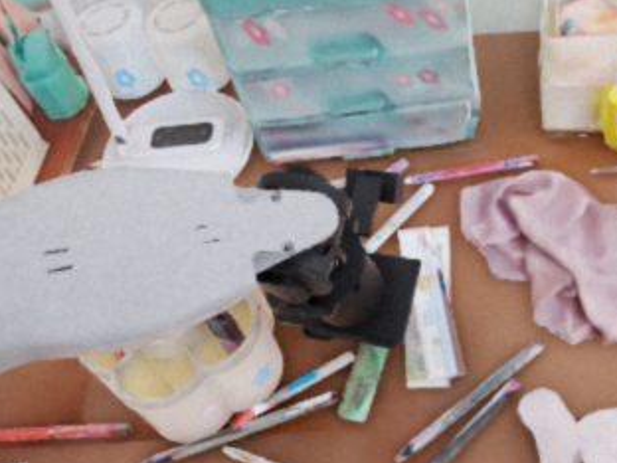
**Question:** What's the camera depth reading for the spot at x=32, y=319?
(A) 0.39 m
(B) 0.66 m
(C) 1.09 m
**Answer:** (A)

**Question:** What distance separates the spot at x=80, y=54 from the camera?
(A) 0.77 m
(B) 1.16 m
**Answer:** (A)

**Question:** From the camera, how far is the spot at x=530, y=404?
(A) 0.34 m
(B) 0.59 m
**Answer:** (B)

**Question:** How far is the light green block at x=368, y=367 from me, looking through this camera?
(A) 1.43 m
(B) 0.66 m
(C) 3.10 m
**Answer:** (B)

